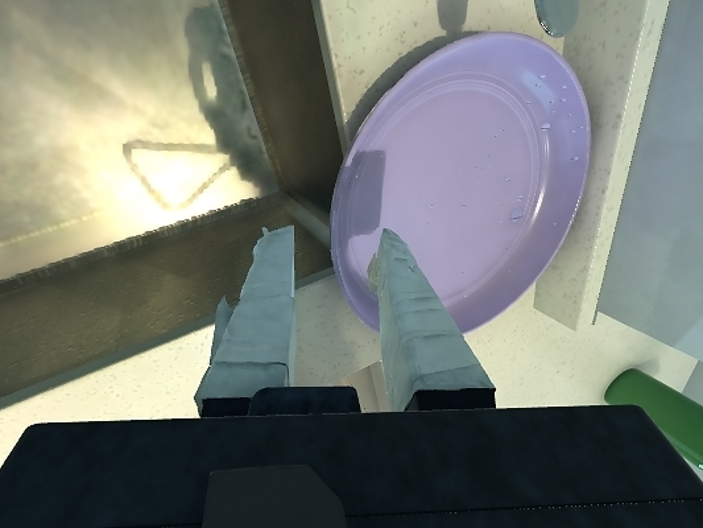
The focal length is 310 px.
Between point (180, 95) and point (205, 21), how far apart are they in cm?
7.3

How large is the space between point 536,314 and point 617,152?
17.7 centimetres

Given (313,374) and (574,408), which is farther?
(313,374)

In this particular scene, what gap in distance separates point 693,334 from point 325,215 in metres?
0.282

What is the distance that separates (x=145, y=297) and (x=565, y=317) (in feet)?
1.217

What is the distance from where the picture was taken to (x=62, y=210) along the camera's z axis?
29.5 centimetres

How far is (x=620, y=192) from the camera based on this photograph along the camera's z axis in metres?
0.236

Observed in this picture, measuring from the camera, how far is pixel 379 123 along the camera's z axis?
0.179 m

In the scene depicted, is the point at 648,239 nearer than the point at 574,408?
No

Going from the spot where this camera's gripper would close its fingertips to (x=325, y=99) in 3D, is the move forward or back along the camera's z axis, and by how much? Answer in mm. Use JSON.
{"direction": "forward", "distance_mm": 54}

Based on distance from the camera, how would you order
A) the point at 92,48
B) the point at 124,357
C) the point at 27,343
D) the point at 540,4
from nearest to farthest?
1. the point at 540,4
2. the point at 124,357
3. the point at 27,343
4. the point at 92,48

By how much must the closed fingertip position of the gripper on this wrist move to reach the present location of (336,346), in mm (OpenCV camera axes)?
(-4, 76, 107)

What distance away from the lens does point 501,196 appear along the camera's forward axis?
0.803ft

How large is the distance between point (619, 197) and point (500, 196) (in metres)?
0.079

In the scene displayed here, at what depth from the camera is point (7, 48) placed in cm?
23.7

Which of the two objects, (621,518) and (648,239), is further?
(648,239)

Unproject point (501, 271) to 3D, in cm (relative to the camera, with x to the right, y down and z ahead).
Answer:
(12.6, 0.6, 27.5)

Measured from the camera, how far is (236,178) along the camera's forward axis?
14.00 inches

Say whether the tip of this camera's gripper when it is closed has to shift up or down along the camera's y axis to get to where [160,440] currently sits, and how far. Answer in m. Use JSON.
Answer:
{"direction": "down", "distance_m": 0.038}

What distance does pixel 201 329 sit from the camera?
0.628 ft

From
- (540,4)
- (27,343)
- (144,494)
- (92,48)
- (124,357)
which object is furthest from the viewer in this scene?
(92,48)

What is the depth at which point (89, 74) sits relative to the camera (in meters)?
0.266

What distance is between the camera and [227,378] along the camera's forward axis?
67 millimetres

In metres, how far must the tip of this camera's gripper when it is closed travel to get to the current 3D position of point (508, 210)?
0.178

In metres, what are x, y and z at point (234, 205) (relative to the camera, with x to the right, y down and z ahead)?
(-0.147, -0.072, 0.366)

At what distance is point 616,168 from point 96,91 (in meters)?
0.435

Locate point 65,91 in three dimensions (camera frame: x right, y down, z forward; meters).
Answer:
(-0.268, -0.160, 0.263)
